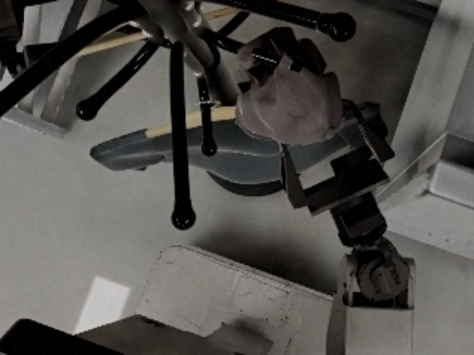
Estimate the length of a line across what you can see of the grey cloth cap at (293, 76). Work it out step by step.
True span ≈ 13.6 cm
Edges: (293, 28), (293, 143)
Span in the image = 143 - 28 = 115 px
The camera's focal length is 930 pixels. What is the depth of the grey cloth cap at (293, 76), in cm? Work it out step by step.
Depth = focal length · true span / span in the image = 930 · 13.6 / 115 = 110.0 cm
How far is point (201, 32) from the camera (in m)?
0.962
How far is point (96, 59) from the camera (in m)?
2.369
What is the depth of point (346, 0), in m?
2.395
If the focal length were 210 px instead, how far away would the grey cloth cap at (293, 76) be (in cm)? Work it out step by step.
Depth = focal length · true span / span in the image = 210 · 13.6 / 115 = 24.8 cm
